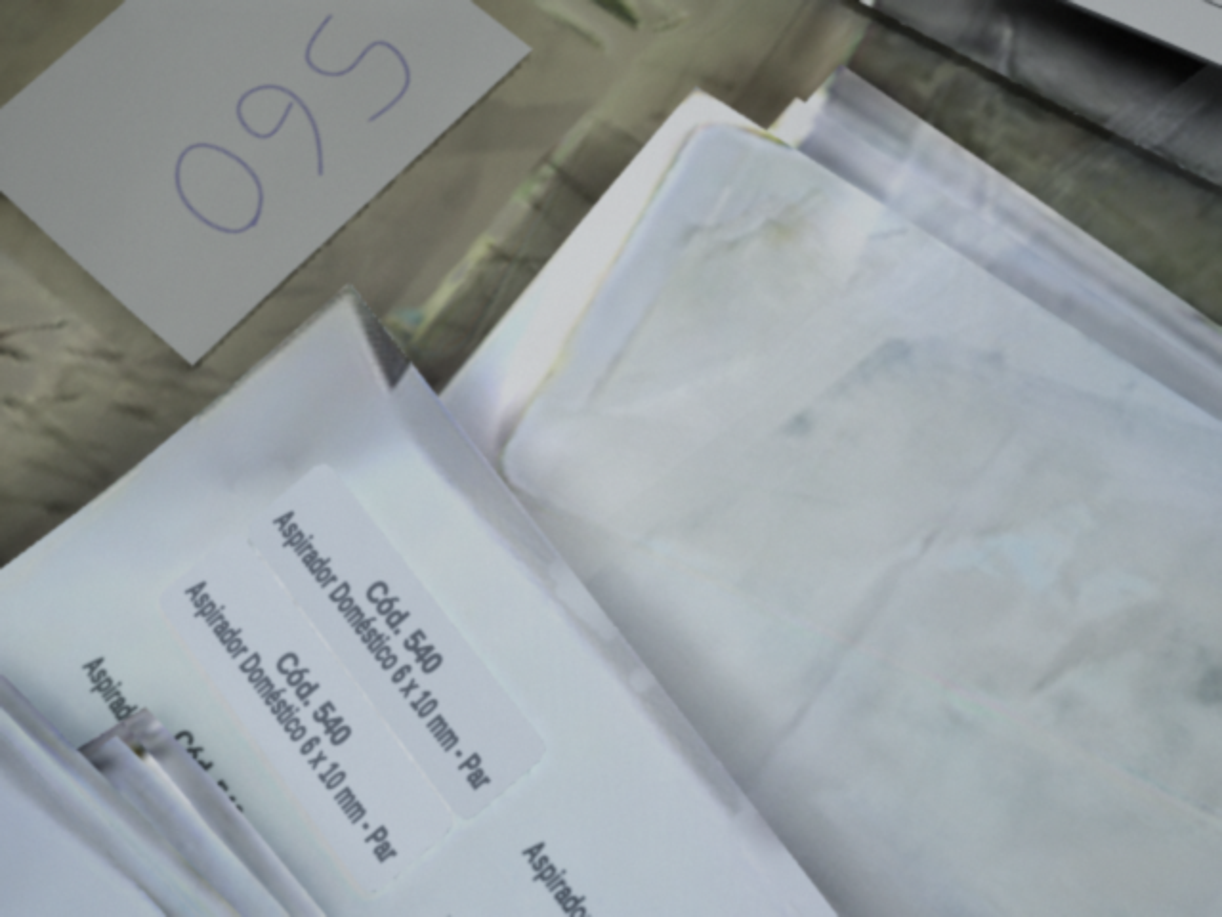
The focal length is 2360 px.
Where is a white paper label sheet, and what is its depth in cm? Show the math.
Position in the image: (461, 740)
Edge pixels: (351, 674), (439, 606)
Size in pixels = sqrt((439 - 351)^2 + (674 - 606)^2) = 111 px
Real size: about 1.3 cm
Distance from the camera = focal length * real size / size in pixels = 2360 * 1.3 / 111 = 27.6 cm
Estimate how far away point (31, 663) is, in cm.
27.4
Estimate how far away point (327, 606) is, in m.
0.268
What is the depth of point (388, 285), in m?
0.300
